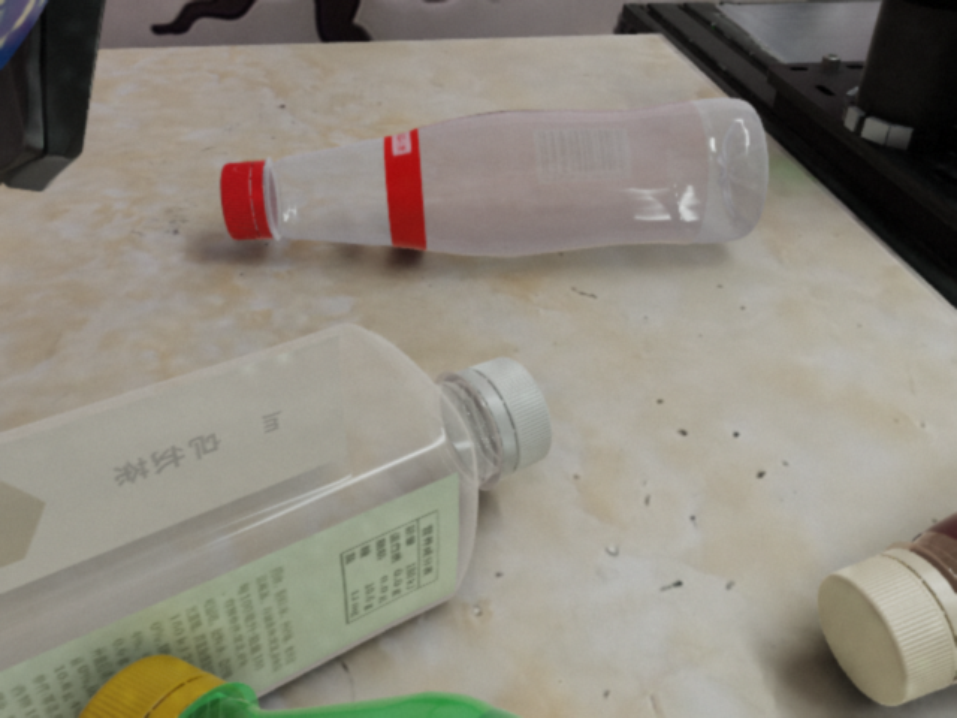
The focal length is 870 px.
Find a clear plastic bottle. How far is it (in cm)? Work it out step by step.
Location: (719, 150)
Endpoints: (251, 199), (768, 167)
Span in pixels = √((768 − 251)² + (199 − 167)²) = 518 px
Real span ≈ 18.9 cm
Depth = focal length × real span ÷ span in pixels = 870 × 18.9 ÷ 518 = 31.7 cm
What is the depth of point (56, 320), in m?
0.306
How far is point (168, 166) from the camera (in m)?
0.414
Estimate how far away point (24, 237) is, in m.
0.355
